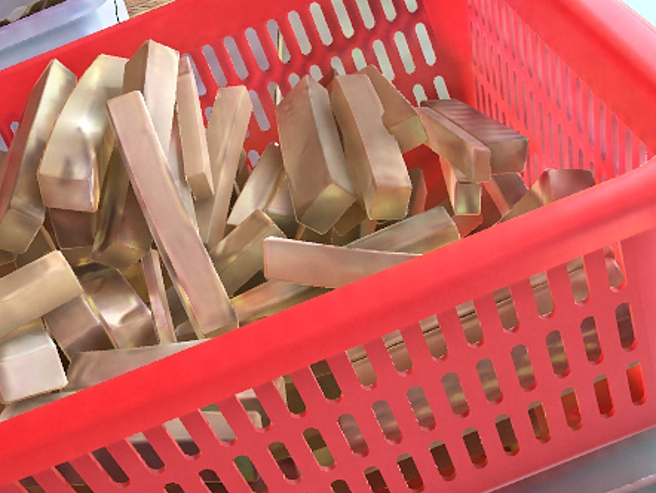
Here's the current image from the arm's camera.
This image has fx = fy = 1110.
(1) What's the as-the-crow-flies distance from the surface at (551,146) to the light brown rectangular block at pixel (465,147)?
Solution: About 1.4 in apart.
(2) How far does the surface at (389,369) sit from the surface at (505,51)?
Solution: They're about 7.2 in apart.
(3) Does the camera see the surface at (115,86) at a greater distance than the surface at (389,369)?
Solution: Yes.
